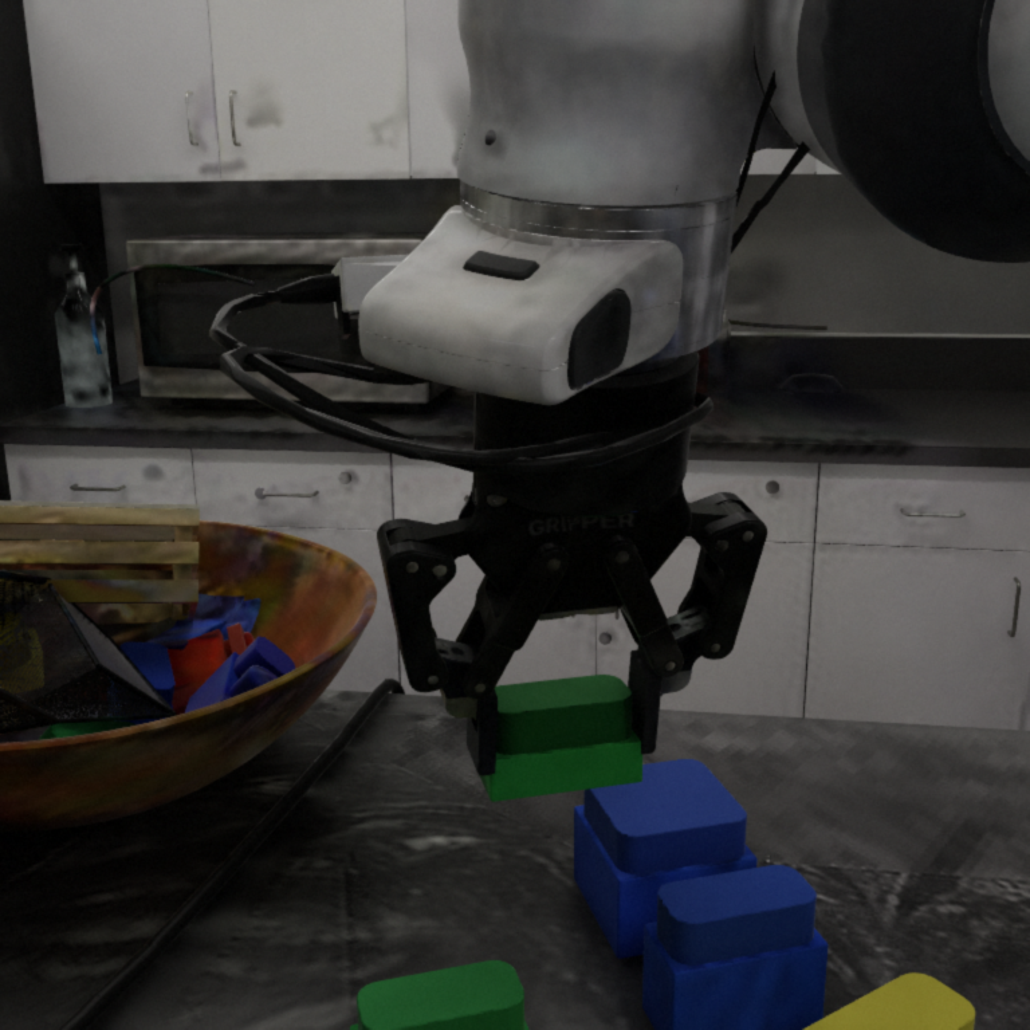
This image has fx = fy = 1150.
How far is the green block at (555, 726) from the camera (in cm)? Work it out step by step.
Actual size: about 4.5 cm
Edges: (550, 680), (564, 792)
Apparent size = sqrt((564 - 550)^2 + (792 - 680)^2) = 113 px
Distance from the camera = focal length * actual size / apparent size = 1150 * 4.5 / 113 = 45.8 cm
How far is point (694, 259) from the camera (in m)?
0.340
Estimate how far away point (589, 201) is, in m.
0.322
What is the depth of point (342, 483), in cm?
222.6
